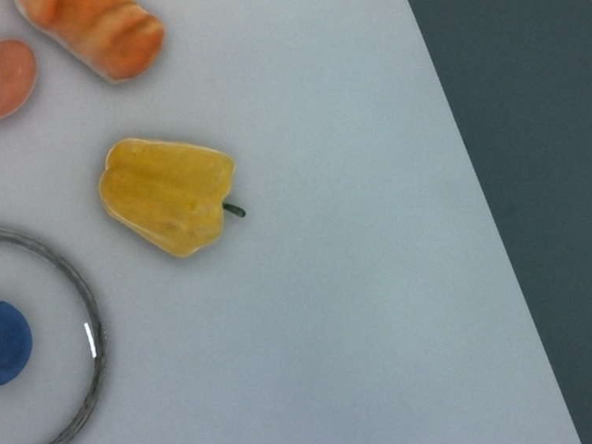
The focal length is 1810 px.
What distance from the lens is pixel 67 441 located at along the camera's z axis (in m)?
1.238

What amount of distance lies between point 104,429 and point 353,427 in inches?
7.12

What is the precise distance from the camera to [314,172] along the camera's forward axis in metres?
1.330

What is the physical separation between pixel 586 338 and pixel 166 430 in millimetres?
1016

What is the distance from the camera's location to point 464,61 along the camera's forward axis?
7.235 ft

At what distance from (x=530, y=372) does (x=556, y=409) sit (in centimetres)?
3.4

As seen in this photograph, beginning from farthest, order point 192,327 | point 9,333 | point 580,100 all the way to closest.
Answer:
point 580,100 > point 192,327 > point 9,333

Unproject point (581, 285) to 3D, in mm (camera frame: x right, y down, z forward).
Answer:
(347, 77, 2193)

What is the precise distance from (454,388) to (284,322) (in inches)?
5.41

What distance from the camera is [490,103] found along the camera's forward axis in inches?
86.80

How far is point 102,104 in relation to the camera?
4.257ft

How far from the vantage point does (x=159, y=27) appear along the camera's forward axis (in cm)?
128.2

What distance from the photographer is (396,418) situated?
51.69 inches

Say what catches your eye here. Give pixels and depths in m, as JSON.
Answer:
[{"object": "yellow bell pepper", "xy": [185, 181], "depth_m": 1.240}, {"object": "orange brown bread roll", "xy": [93, 28], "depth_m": 1.270}]

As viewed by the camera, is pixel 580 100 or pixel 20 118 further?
pixel 580 100

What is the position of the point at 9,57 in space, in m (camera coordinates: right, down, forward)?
(-0.195, -0.112, 1.241)

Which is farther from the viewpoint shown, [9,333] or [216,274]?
[216,274]

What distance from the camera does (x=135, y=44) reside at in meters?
1.274
